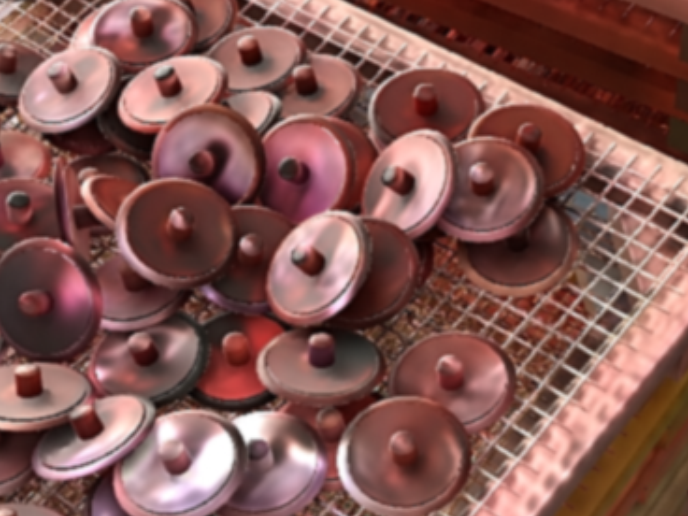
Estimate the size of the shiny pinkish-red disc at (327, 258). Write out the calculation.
True size ≈ 7.1 cm
Edge pixels: (274, 312), (364, 222)
Apparent size = sqrt((364 - 274)^2 + (312 - 222)^2) = 127 px
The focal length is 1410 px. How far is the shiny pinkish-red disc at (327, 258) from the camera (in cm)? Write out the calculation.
Distance = focal length * true size / apparent size = 1410 * 7.1 / 127 = 78.8 cm
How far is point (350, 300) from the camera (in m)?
0.766
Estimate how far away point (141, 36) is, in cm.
90.8
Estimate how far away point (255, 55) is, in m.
0.903
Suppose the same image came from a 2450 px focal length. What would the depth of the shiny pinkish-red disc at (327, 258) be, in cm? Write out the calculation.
Distance = focal length * true size / apparent size = 2450 * 7.1 / 127 = 137.0 cm
